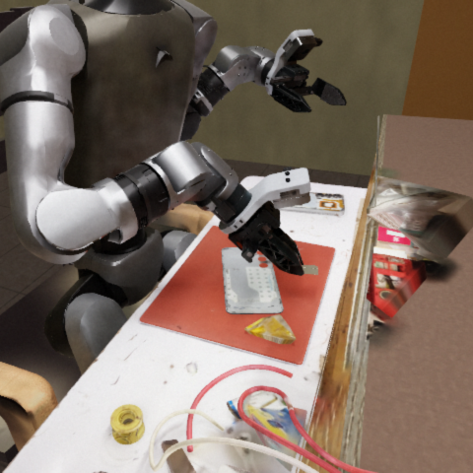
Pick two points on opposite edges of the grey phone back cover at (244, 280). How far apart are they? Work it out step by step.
Real size ≈ 7.2 cm
Edges: (223, 282), (275, 279)
Size in the image = √((275 − 223)² + (282 − 279)²) = 52 px
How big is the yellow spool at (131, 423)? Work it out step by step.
Real size ≈ 2.9 cm
Edges: (111, 427), (143, 421)
Size in the image = √((143 − 111)² + (427 − 421)²) = 33 px
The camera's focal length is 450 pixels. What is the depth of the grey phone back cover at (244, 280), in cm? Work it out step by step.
Distance from the camera = focal length × real size ÷ size in the image = 450 × 7.2 ÷ 52 = 62.3 cm
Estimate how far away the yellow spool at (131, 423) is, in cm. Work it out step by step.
Distance from the camera = focal length × real size ÷ size in the image = 450 × 2.9 ÷ 33 = 39.5 cm
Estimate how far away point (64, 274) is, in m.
1.26
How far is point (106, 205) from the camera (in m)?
0.42
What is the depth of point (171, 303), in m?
0.59
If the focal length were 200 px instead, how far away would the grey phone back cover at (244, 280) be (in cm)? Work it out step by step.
Distance from the camera = focal length × real size ÷ size in the image = 200 × 7.2 ÷ 52 = 27.7 cm
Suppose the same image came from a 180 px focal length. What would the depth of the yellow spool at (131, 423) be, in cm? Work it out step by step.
Distance from the camera = focal length × real size ÷ size in the image = 180 × 2.9 ÷ 33 = 15.8 cm
